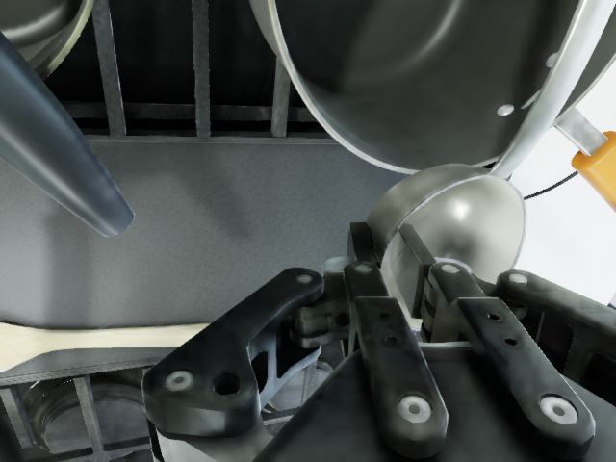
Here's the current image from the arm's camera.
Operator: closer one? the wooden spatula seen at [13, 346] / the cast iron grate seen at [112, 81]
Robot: cast iron grate
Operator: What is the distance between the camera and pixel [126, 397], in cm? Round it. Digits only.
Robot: 46
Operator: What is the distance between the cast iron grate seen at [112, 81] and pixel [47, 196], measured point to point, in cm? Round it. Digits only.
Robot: 10
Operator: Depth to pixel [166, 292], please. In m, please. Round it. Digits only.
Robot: 0.37
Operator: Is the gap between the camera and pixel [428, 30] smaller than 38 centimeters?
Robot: Yes.
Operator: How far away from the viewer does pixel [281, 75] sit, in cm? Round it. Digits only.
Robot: 29
